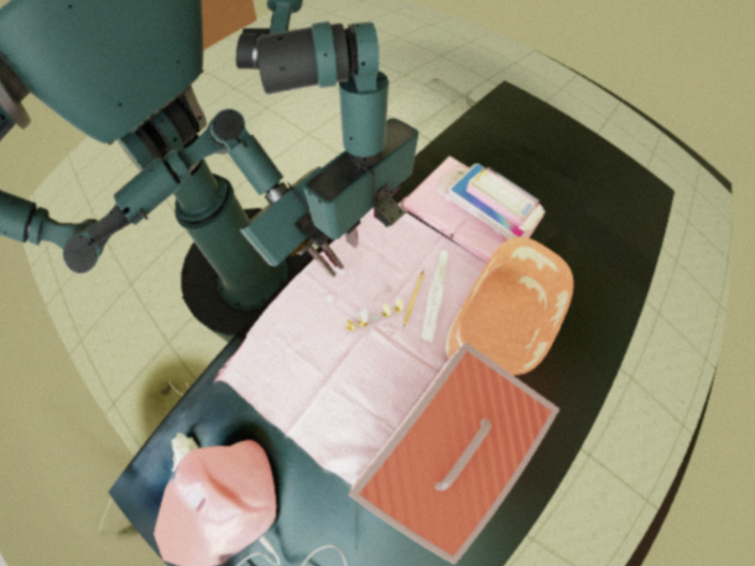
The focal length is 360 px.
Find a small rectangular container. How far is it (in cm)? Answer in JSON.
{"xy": [513, 200], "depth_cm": 63.3}
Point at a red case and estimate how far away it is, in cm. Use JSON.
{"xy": [430, 473], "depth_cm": 36.6}
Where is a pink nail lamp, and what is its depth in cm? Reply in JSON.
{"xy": [191, 514], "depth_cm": 40.5}
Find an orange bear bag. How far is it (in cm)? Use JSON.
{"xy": [494, 312], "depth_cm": 61.5}
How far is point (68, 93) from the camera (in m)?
0.293
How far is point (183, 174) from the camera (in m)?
0.443
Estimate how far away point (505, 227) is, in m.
0.624
